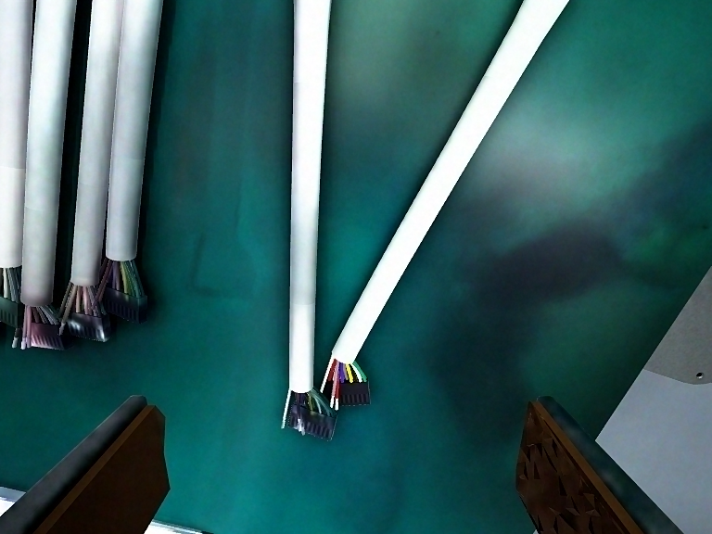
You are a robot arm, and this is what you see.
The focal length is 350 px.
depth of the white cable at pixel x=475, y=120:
0.143 m.
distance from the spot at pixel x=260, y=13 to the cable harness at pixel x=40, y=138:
0.105 m.
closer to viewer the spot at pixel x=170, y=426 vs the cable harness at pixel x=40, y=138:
The cable harness at pixel x=40, y=138.
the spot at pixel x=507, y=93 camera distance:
0.142 m.
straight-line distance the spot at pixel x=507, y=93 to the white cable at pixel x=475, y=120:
0.017 m.
